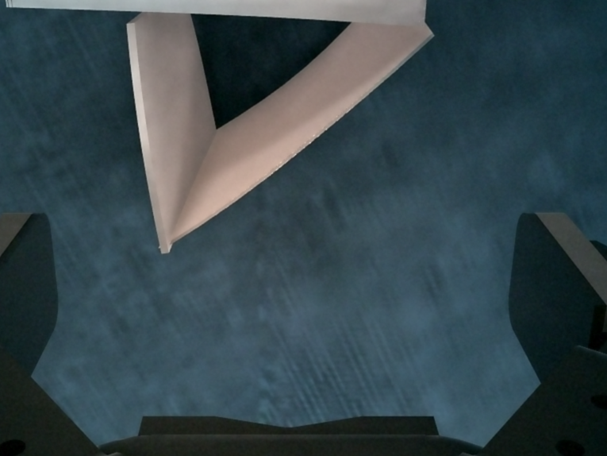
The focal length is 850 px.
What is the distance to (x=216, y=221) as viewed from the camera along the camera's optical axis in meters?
0.195

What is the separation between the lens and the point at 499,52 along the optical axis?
0.180 m

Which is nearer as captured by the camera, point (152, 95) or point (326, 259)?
point (152, 95)

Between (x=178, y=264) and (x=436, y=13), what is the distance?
0.267ft

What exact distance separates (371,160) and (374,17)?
7.3 centimetres

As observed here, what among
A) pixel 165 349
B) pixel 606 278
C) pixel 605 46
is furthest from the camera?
pixel 165 349

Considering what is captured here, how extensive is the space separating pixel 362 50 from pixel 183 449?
3.37 inches

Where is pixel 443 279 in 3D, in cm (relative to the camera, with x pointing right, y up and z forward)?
(3.3, -1.2, 20.2)

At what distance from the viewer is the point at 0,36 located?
17.8 cm

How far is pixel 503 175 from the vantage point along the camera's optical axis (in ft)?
0.628

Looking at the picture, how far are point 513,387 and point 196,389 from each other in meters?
0.080

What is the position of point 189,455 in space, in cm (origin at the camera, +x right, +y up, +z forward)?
(-1.1, -2.2, 8.2)

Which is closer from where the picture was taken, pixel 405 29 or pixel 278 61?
pixel 405 29

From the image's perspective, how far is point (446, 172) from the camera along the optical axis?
7.52 inches

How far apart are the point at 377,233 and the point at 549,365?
7.2 centimetres

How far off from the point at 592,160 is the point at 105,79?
108 mm

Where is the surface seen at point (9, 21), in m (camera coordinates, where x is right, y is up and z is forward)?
(-0.062, 0.043, 0.176)

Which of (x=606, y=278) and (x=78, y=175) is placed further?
(x=78, y=175)

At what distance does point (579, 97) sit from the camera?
0.604 ft

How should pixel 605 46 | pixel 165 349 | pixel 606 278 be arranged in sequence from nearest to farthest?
pixel 606 278 → pixel 605 46 → pixel 165 349

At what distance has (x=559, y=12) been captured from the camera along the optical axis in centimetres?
17.7

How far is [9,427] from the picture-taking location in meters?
0.076

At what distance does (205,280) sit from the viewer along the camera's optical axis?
0.202 m
